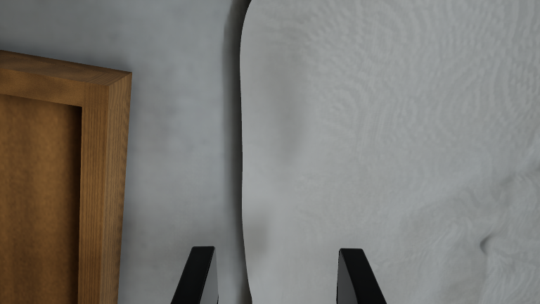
The distance from the fingertips to the wooden tray located at x=103, y=161 is 6.7 cm.
The TCP, moving up or down in the tool frame to center on the point at x=337, y=87, needs to go 5.2 cm up.
Horizontally, the point at x=201, y=103 is offset from the gripper to the left.
The gripper is lined up with the point at x=143, y=112 once it moves 5.0 cm to the left and 4.1 cm up.
Lining my fingers up with the point at x=337, y=87 takes a sideways move of 2.1 cm to the right.
The up/down offset of the point at x=201, y=103 from the tool axis, in the gripper frame, is 4.5 cm up.
Only counting the approach direction, the point at x=201, y=103 is forward of the fingertip plane by 4.1 cm.
